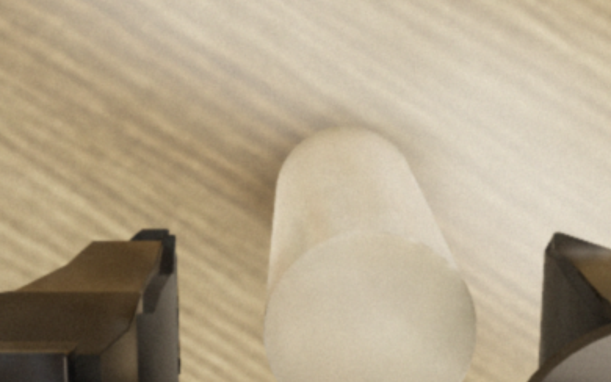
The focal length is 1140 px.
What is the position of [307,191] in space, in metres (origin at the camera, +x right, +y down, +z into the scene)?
(0.000, 0.000, 0.190)

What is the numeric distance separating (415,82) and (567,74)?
0.032 m

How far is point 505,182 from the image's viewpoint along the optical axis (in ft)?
0.805

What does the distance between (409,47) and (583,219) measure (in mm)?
54

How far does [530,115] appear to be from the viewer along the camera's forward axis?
242mm

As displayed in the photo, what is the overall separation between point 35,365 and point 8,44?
0.475 ft

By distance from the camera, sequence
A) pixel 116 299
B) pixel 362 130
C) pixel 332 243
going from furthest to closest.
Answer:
1. pixel 362 130
2. pixel 332 243
3. pixel 116 299

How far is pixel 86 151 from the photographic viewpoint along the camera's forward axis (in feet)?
0.799

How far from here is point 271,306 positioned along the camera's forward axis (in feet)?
0.513

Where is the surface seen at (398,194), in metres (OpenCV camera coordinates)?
(0.015, 0.001, 0.182)

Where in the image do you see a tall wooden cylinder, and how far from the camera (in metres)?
(347,257), 0.155 metres

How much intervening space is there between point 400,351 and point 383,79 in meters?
0.095

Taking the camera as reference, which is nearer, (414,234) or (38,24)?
(414,234)

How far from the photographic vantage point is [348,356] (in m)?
0.158

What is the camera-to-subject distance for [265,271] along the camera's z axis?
9.81 inches

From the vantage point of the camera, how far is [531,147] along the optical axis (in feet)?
0.800

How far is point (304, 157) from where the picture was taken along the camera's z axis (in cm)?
22.2

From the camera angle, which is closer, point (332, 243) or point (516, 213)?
point (332, 243)
